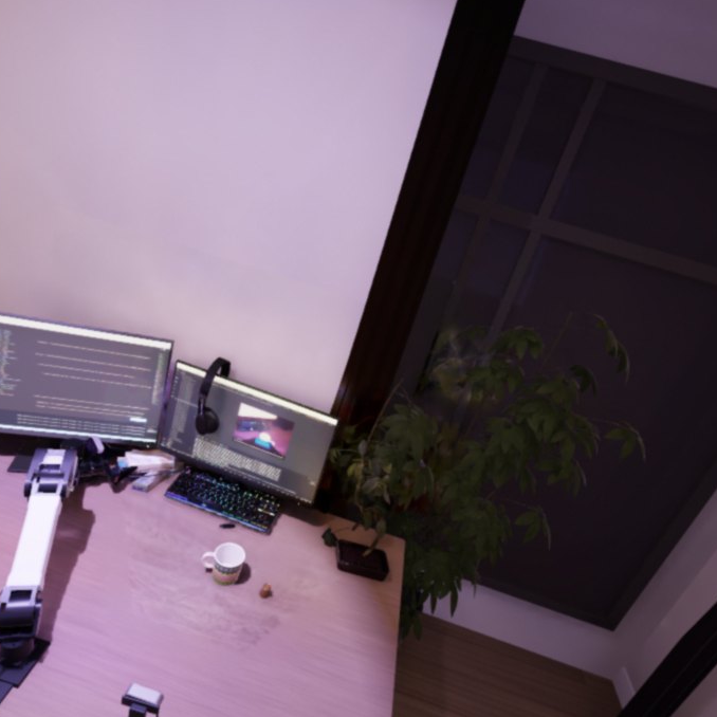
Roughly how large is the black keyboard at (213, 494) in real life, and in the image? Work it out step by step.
True span ~ 34.9 cm
Edges: (174, 480), (275, 517)
Span in pixels = sqrt((275 - 174)**2 + (517 - 480)**2) = 108 px
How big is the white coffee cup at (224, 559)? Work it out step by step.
True span ~ 9.6 cm
Edges: (216, 548), (237, 577)
Span in pixels = sqrt((237 - 216)**2 + (577 - 548)**2) = 36 px
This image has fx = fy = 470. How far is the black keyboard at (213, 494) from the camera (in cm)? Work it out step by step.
Depth = focal length * true span / span in pixels = 470 * 34.9 / 108 = 151.9 cm
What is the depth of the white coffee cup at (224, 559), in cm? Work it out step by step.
Depth = focal length * true span / span in pixels = 470 * 9.6 / 36 = 125.3 cm
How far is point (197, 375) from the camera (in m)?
1.442
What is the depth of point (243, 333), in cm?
145.8
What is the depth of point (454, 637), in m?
2.187
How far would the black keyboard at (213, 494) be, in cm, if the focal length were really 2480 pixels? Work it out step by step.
Depth = focal length * true span / span in pixels = 2480 * 34.9 / 108 = 801.4 cm
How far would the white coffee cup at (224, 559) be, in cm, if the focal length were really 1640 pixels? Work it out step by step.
Depth = focal length * true span / span in pixels = 1640 * 9.6 / 36 = 437.3 cm
